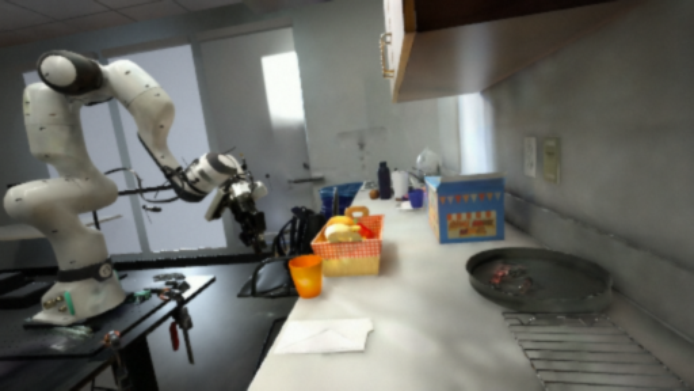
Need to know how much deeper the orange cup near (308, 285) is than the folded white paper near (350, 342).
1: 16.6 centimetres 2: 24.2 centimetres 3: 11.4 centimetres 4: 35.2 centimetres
1: 16.6 centimetres
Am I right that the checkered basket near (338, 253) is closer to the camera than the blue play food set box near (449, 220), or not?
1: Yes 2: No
1: Yes
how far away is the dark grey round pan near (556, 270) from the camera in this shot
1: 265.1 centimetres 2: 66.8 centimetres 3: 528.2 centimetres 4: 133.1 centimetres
2: 66.8 centimetres
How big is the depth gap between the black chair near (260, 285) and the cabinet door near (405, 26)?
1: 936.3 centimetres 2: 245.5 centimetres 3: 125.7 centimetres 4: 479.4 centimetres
3: 125.7 centimetres
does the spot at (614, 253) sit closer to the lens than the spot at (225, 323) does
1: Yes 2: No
1: Yes
